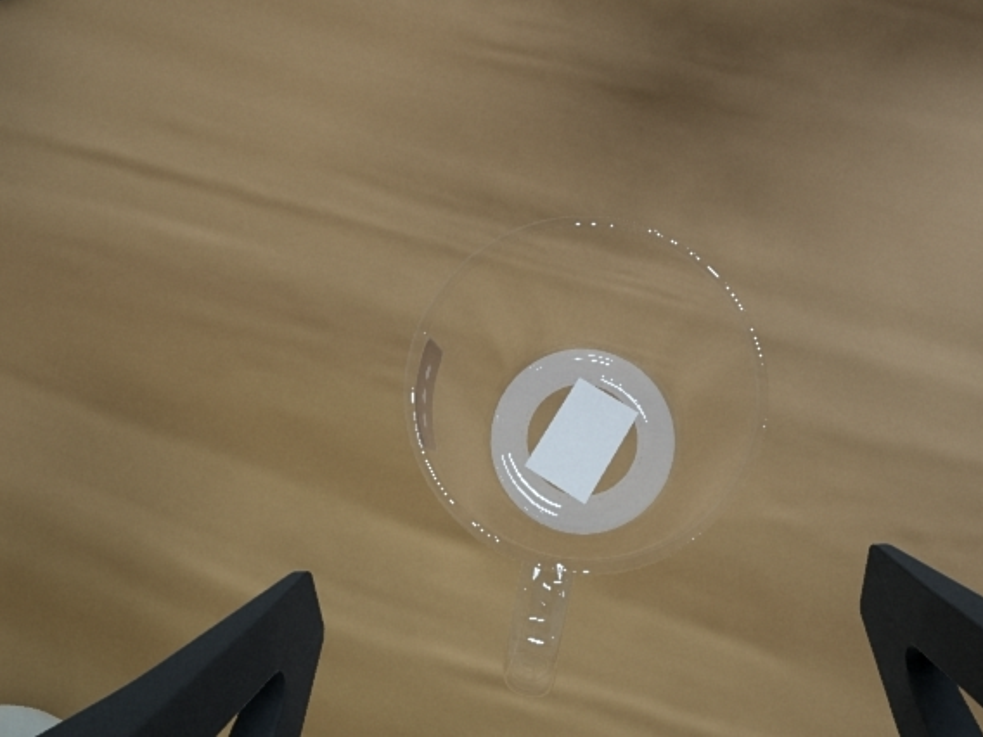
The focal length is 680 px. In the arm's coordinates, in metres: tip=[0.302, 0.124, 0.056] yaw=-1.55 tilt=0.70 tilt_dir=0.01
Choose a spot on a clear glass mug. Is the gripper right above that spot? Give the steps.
Clear glass mug: at (658, 426)
Going straight down, the gripper lands at: (582, 557)
Error right in the image ≈ 0.027 m
Error up in the image ≈ 0.041 m
Image right, in the arm's axes = (cos(yaw), sin(yaw)) = (cos(-1.55), sin(-1.55)) = (0.021, -1.000)
Image up, in the arm's axes = (-sin(yaw), cos(yaw)) = (1.000, 0.021)
Move = error right × image right + error up × image up = 0.027 × (0.021, -1.000) + 0.041 × (1.000, 0.021) = (0.042, -0.026) m
Target = tip + move = (0.302, 0.124) + (0.042, -0.026) = (0.344, 0.098) m
Distance to move = √(0.042² + (-0.026)²) = 0.049 m
Lined up (within 0.02 m)? 0.049 ≥ 0.02, so no
